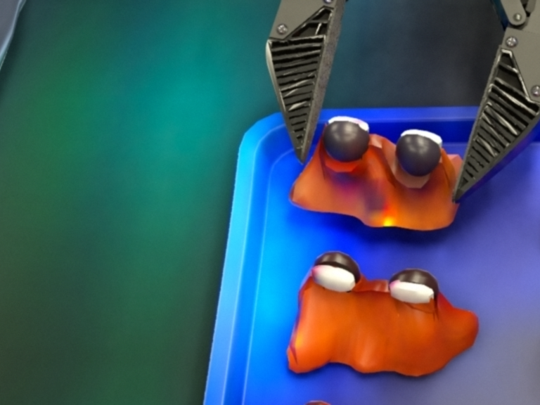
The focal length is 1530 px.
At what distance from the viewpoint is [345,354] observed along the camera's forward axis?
0.639 meters

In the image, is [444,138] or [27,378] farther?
[444,138]

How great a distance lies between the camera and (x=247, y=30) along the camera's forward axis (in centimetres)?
79.7

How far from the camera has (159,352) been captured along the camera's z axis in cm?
65.9

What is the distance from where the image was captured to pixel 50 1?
827 mm

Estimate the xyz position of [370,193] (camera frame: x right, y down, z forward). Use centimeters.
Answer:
(4.4, -0.4, 67.0)

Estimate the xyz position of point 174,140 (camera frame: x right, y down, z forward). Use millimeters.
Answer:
(-46, -30, 747)

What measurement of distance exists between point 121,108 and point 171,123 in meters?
0.028

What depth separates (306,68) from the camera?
67.2cm

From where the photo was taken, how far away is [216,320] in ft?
2.130

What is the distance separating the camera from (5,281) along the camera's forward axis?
27.35 inches

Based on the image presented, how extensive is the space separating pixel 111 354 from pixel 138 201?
90 millimetres

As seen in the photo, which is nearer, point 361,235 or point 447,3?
point 361,235

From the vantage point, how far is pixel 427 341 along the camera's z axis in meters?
0.623

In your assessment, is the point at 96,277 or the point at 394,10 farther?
the point at 394,10

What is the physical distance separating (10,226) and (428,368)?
21.3 centimetres

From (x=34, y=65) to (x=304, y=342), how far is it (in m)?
0.246
